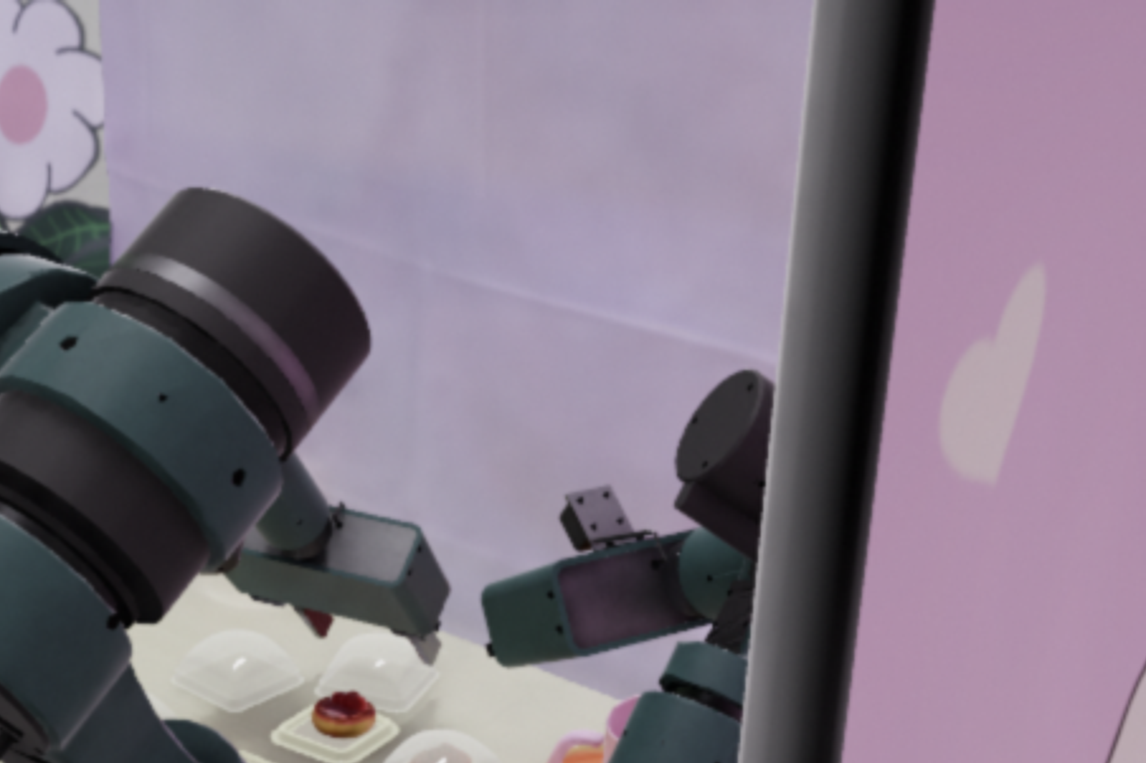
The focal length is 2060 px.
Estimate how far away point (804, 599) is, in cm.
45.2
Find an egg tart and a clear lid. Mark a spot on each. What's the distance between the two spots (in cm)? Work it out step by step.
Egg tart: at (361, 713), depth ≈ 138.4 cm
Clear lid: at (257, 665), depth ≈ 143.0 cm
Difference across the image ≈ 8.2 cm
Depth difference = 143.0 - 138.4 = 4.6 cm
Total distance = √(difference across the image² + depth difference²) = √(8.2² + 4.6²) = 9.4 cm
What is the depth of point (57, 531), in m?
0.544
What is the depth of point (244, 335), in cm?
56.7
